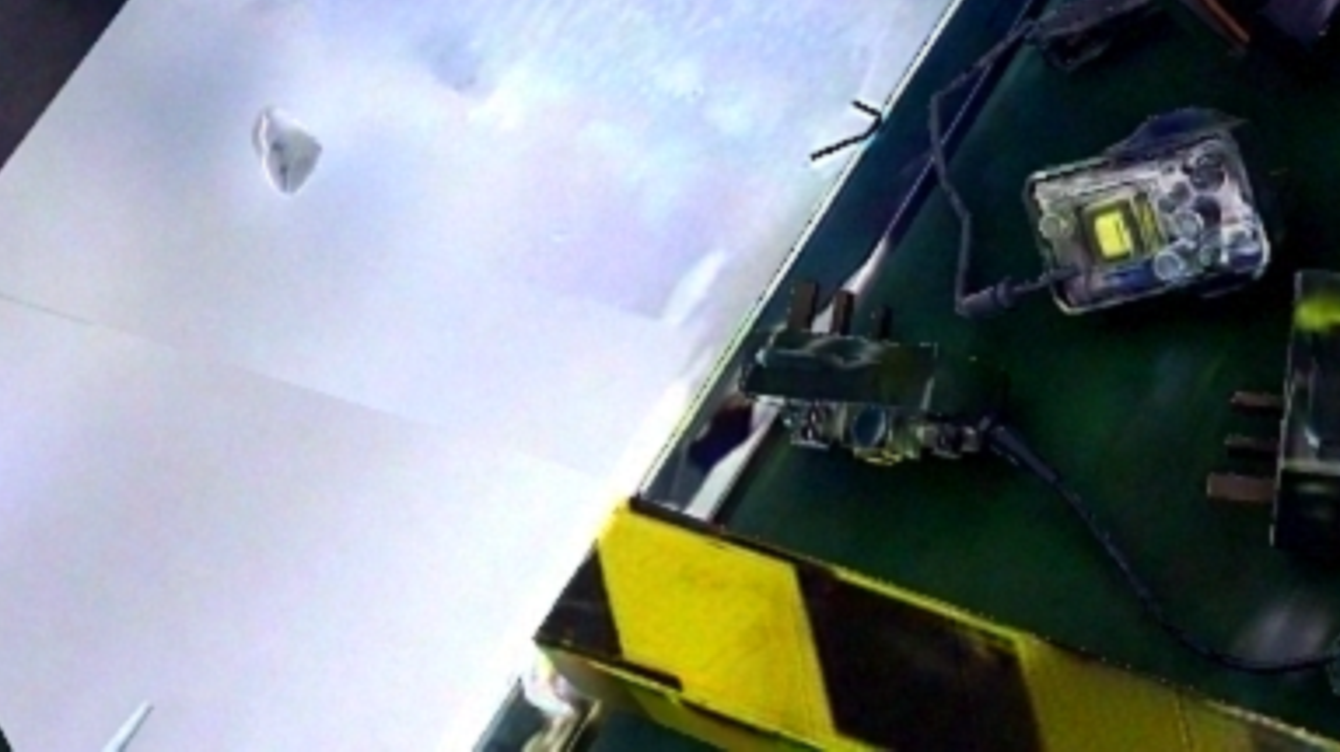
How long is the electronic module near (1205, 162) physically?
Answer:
The true length of the electronic module near (1205, 162), not its pixel size, is 0.08 metres.
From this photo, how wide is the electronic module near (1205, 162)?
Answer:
Width-wise, the electronic module near (1205, 162) comes in at 0.05 metres.
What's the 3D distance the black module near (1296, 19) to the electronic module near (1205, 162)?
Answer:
The electronic module near (1205, 162) lies at a distance from the black module near (1296, 19) of about 0.06 metres.
